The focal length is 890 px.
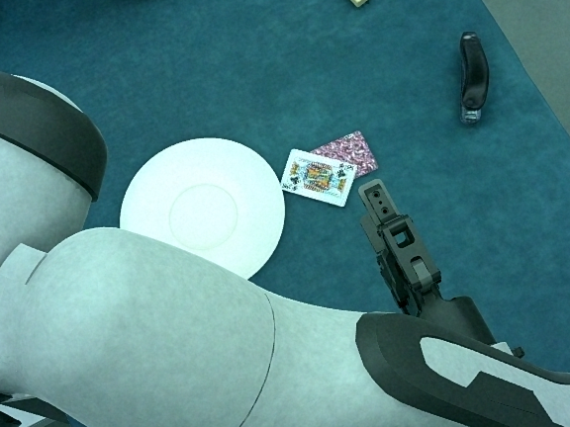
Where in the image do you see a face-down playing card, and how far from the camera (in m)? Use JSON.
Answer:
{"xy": [349, 151], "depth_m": 1.114}

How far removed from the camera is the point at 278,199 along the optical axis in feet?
3.576

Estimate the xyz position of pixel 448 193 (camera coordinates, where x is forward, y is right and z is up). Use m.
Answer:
(1.086, 0.200, 0.025)

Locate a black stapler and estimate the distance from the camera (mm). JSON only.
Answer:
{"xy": [474, 98], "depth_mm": 1069}

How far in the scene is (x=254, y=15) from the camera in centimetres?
119.4

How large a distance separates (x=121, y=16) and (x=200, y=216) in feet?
1.038

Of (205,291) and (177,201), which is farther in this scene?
(177,201)

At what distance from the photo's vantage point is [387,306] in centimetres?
104.9

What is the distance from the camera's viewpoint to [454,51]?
45.15 inches

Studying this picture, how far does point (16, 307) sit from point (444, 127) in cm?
76.8

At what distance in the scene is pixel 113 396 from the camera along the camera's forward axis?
424 mm

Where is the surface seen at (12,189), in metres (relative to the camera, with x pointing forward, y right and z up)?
(0.460, -0.140, 0.012)

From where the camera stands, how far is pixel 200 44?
118.8 cm

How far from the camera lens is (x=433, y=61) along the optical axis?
1.145 m

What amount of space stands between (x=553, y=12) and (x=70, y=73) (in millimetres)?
1184

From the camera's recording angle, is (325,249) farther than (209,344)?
Yes

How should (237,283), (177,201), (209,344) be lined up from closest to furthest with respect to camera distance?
(209,344) < (237,283) < (177,201)

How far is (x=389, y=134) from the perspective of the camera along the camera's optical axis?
1119 millimetres

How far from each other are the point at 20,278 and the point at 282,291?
2.091ft
